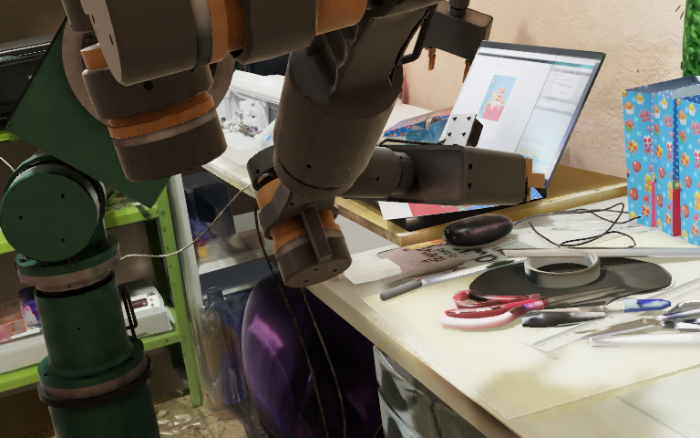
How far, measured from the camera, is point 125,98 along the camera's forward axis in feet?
2.130

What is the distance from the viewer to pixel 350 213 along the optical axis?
142.6cm

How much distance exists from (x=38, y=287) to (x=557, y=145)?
0.775 metres

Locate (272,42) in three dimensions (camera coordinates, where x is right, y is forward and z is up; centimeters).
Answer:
(-3.0, 33.7, 6.7)

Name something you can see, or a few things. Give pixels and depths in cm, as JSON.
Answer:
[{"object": "cream desk mat", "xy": [491, 366], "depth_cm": 89.5}, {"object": "long blue-grey stick", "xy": [458, 274], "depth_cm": 112.7}, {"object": "tape roll", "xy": [591, 262], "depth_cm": 109.9}, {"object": "red handled scissors", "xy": [458, 318], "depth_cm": 98.7}]

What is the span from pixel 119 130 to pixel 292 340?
4.597ft

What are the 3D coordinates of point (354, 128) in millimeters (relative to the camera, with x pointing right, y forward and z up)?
(2, 463, 47)

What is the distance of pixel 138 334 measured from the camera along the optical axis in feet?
7.629

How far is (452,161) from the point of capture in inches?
28.02

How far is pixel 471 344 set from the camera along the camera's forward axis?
0.948 metres

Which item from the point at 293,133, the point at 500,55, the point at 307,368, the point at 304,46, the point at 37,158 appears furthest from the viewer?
the point at 307,368

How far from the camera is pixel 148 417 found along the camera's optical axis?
1.159 m

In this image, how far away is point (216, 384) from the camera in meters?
2.433

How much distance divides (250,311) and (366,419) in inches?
17.17

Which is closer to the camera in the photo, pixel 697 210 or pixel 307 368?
pixel 697 210

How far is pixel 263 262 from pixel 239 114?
77.0cm

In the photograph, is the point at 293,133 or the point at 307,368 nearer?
the point at 293,133

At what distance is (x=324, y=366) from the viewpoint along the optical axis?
1959mm
